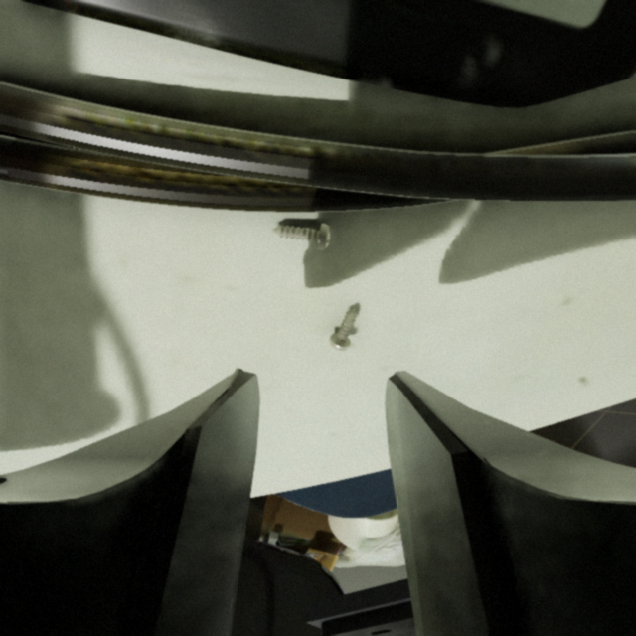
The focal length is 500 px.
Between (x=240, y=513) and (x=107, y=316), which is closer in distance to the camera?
(x=240, y=513)

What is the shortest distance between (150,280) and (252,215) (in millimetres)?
37

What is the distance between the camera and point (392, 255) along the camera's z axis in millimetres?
136

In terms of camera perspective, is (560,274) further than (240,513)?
Yes

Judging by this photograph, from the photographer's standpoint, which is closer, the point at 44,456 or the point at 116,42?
the point at 116,42

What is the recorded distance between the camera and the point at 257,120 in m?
0.110

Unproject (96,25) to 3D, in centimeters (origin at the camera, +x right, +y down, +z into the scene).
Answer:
(-4.3, -5.7, 9.7)

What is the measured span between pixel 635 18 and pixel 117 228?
12.1 cm

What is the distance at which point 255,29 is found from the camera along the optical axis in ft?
0.309

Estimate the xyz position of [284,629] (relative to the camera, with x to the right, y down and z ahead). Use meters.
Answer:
(-0.055, 0.517, 0.829)

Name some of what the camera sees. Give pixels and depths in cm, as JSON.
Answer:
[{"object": "small silver screw", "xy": [343, 334], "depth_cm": 15.0}]

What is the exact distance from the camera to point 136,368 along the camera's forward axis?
0.167m

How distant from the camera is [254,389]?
0.118 metres

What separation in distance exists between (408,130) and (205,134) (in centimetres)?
4.5

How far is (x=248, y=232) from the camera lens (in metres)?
0.130

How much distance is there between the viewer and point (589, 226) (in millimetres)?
131

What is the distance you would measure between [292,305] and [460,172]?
0.065 m

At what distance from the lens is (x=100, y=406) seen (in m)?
0.181
